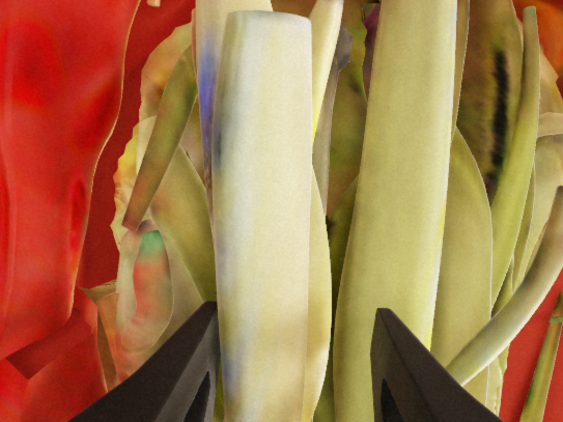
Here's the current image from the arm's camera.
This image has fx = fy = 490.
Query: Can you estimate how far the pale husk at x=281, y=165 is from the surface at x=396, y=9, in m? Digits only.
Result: 0.065
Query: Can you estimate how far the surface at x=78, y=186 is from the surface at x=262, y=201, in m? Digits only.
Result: 0.053
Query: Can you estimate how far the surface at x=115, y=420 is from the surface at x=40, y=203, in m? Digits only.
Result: 0.062
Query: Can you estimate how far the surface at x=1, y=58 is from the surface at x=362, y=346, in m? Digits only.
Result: 0.107
